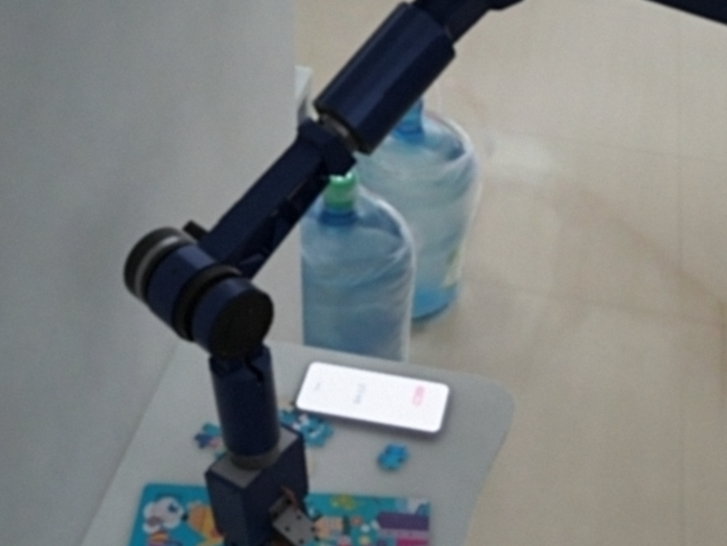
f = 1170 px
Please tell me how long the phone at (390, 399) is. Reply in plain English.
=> At full length, the phone at (390, 399) measures close to 0.17 m.
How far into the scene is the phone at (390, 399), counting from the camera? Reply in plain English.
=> The z-distance from the camera to the phone at (390, 399) is 1.35 m.
